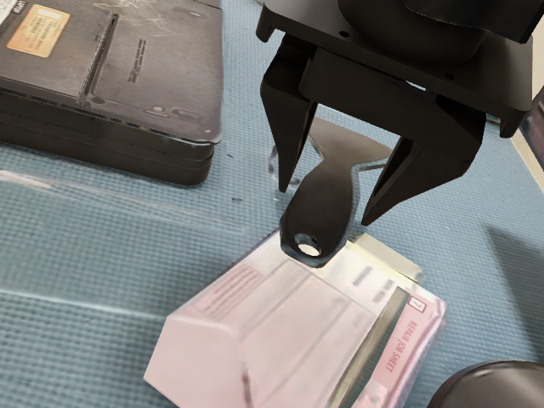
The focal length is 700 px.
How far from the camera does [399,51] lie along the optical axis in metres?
0.245

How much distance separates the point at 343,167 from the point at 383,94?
0.111 m

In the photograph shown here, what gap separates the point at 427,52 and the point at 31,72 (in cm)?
23.0

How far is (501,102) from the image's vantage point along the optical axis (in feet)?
0.797

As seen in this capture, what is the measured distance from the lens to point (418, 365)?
332 mm

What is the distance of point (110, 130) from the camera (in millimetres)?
373

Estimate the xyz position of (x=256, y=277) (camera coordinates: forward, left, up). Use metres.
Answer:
(0.346, 0.008, -0.036)

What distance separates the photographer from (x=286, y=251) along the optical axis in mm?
294

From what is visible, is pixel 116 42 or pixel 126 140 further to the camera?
pixel 116 42

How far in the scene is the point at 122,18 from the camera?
0.477 m

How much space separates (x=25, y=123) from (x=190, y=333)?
5.97 inches

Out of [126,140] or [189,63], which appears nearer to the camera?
[126,140]

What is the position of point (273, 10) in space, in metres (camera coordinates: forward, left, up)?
(0.245, 0.000, 0.068)

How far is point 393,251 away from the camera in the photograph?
15.87 inches

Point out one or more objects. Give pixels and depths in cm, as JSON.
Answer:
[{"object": "black plastic scraper", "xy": [319, 191], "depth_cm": 33.7}, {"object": "metal tweezers", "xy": [359, 373], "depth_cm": 30.5}]

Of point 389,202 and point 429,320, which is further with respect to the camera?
point 429,320

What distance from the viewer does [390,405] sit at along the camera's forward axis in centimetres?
30.5

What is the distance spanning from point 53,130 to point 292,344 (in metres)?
0.171
